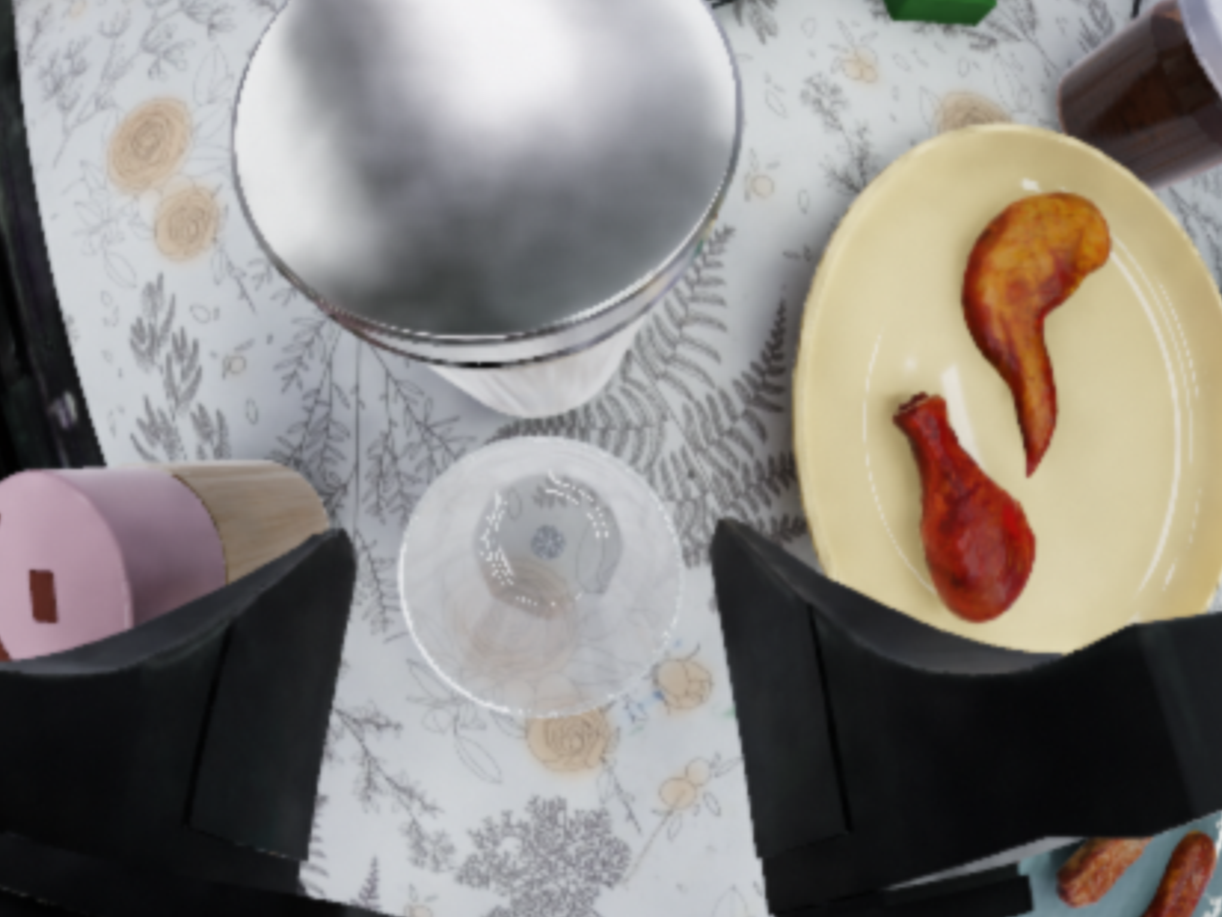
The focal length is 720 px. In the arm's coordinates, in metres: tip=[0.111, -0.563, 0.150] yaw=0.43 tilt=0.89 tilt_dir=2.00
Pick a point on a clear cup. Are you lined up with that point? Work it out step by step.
Clear cup: at (496, 544)
Where the gripper would land, going straight down: (537, 496)
Offset right in the picture: about -0.012 m
Offset up in the picture: about -0.014 m
Picture right, in the arm's axes = (cos(yaw), sin(yaw)) = (cos(0.43), sin(0.43)) = (0.909, 0.417)
Picture up, in the arm's axes = (-sin(yaw), cos(yaw)) = (-0.417, 0.909)
Move = offset right * picture right + offset up * picture up = -0.012 * (0.909, 0.417) + (-0.014) * (-0.417, 0.909) = (-0.005, -0.018) m
Target = tip + move = (0.111, -0.563) + (-0.005, -0.018) = (0.106, -0.581) m
Distance to move = sqrt((-0.005)^2 + (-0.018)^2) = 0.019 m
Lined up (within 0.02 m)? 0.019 < 0.02, so yes
